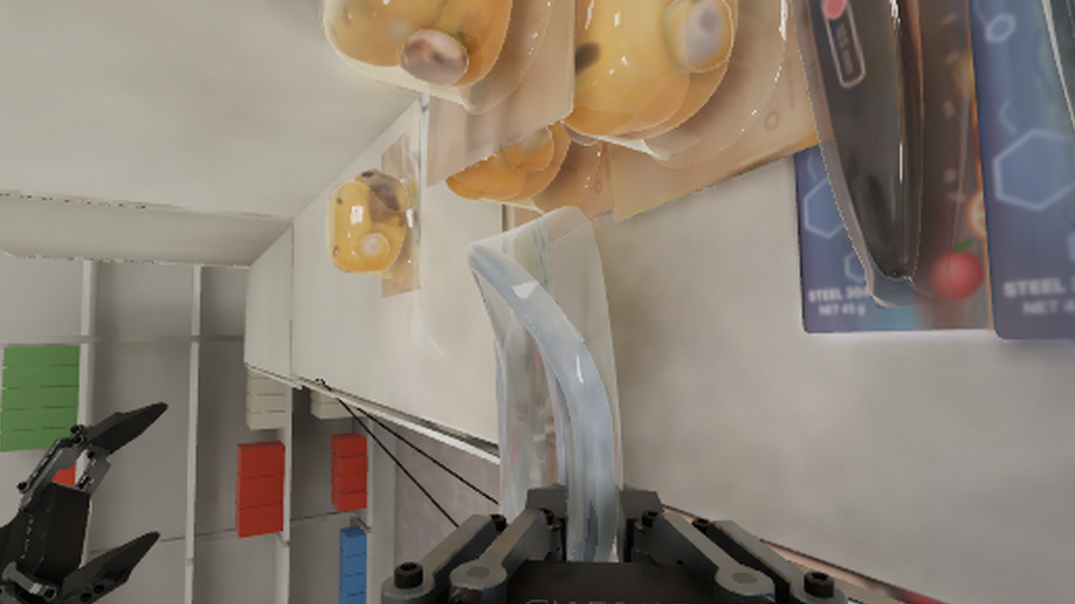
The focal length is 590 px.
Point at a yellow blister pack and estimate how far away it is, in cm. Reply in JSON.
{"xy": [386, 225], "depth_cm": 55.5}
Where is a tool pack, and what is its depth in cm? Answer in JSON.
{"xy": [928, 240], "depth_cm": 15.9}
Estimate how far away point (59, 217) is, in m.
1.135
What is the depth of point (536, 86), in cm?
21.9
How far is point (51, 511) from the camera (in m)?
0.400
